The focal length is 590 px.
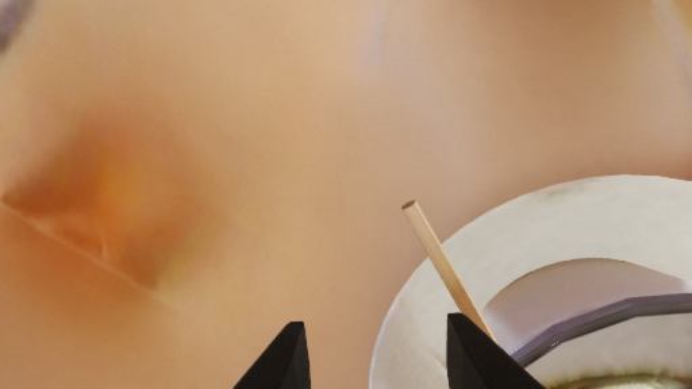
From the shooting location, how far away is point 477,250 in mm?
210

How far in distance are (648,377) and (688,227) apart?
75mm

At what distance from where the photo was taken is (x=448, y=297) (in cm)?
22.4

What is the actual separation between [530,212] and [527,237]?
1.9cm

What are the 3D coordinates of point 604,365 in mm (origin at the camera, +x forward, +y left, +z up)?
(243, -107, -71)

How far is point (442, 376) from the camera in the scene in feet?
0.79

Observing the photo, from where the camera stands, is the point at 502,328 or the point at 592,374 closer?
the point at 502,328

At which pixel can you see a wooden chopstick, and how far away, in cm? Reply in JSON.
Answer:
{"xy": [460, 296], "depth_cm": 14.8}

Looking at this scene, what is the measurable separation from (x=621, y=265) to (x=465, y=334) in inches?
5.16

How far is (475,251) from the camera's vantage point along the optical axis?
0.687ft

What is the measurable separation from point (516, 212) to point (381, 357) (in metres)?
0.07

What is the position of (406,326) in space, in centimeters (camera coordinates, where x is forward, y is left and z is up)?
(21.6, -2.2, -4.9)

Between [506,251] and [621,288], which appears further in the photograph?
[506,251]

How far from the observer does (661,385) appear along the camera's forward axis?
243 mm

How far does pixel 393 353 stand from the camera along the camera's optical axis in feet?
0.72

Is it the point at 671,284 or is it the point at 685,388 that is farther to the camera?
the point at 685,388

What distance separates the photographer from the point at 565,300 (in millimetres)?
178

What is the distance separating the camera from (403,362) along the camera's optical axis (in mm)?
226
